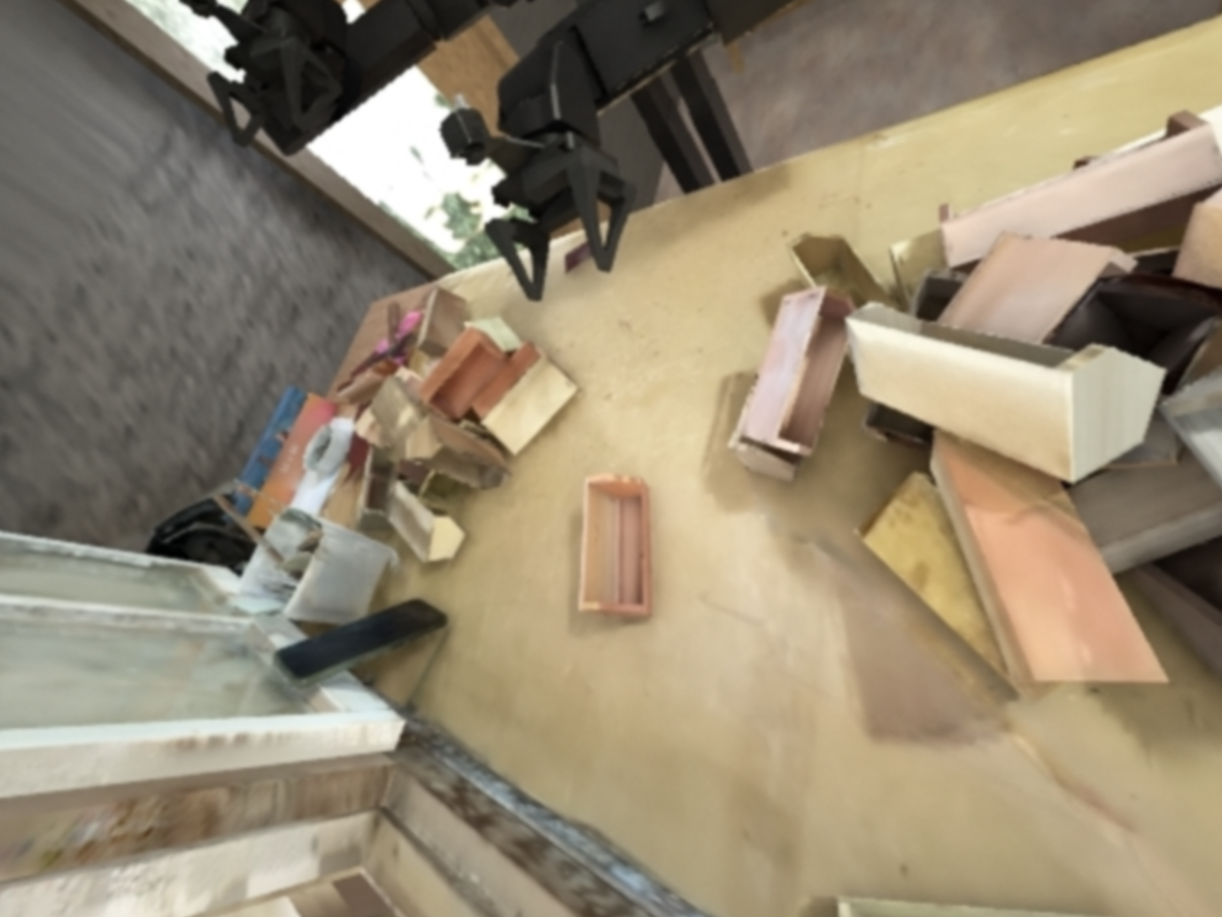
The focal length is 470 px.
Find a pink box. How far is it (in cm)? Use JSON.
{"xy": [782, 398], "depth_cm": 34.8}
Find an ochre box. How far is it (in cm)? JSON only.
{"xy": [906, 532], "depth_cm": 31.1}
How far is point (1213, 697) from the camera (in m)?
0.243
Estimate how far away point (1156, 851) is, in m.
0.233
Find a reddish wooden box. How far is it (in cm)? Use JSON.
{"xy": [621, 532], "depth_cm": 48.6}
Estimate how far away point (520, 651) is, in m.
0.495
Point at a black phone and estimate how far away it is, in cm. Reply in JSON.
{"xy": [366, 633], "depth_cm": 52.9}
